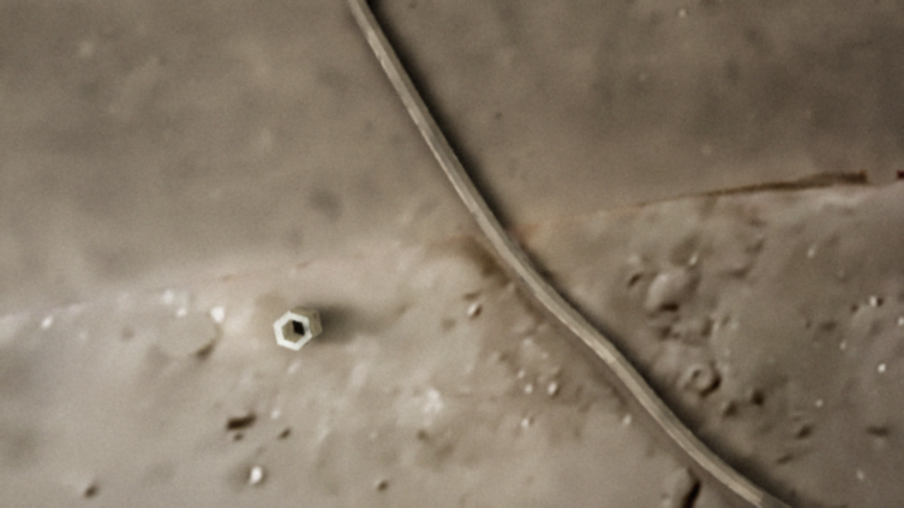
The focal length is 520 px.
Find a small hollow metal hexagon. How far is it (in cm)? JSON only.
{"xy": [294, 342], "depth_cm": 29.2}
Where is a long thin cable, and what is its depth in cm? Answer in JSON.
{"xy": [514, 258], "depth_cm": 30.5}
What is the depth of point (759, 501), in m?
0.308
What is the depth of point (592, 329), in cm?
30.9
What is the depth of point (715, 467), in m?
0.307
